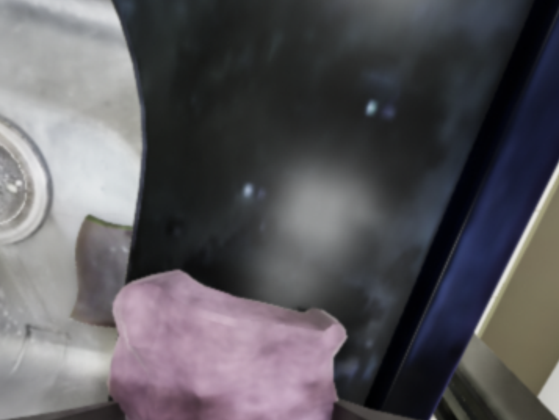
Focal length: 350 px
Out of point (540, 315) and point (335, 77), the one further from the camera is point (540, 315).
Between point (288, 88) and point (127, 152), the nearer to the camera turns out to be point (288, 88).
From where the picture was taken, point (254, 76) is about 98 mm away.
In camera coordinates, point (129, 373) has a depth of 95 mm.
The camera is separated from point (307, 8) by 95 mm.
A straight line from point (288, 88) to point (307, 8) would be 20 mm long.
